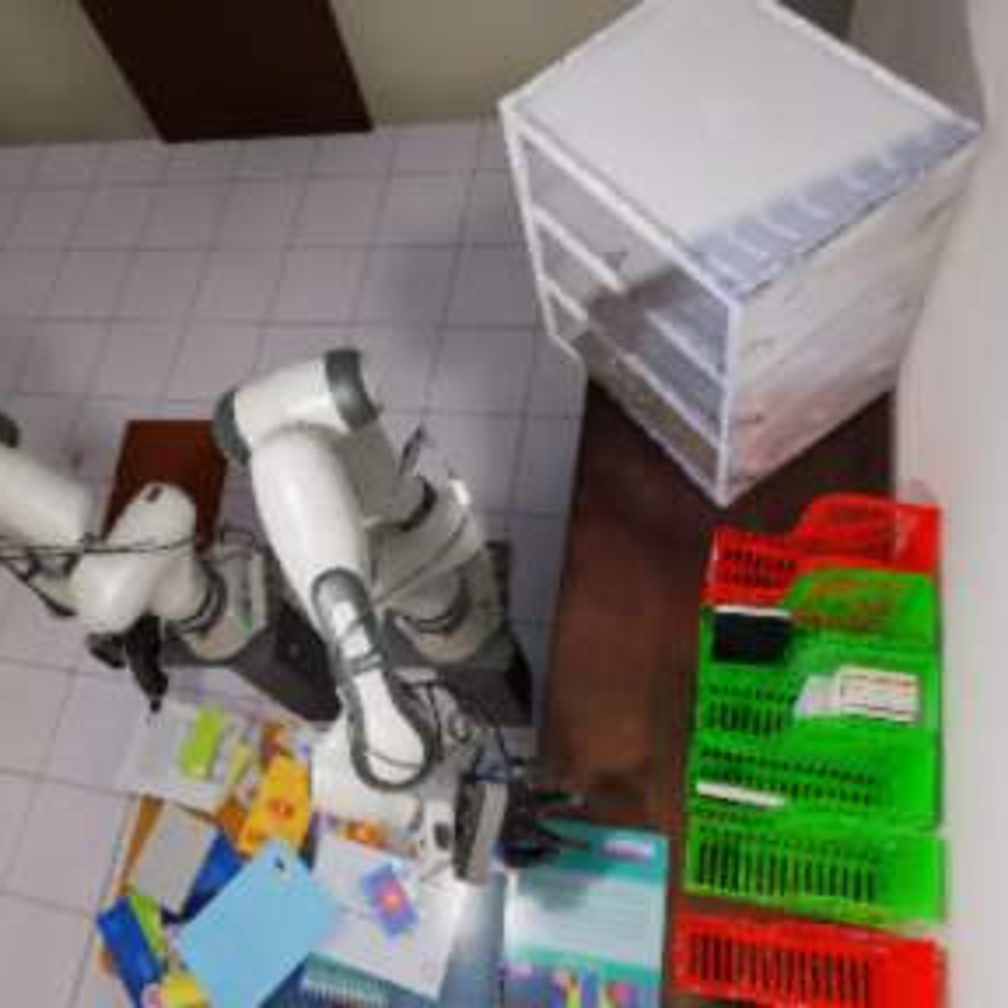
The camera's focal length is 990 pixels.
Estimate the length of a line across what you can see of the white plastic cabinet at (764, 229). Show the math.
True size: about 65.9 cm
Edge pixels: (581, 45), (902, 367)
Size in pixels = sqrt((902 - 581)^2 + (367 - 45)^2) = 455 px
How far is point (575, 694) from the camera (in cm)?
146.4
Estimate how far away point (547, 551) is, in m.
2.531
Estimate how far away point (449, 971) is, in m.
1.517
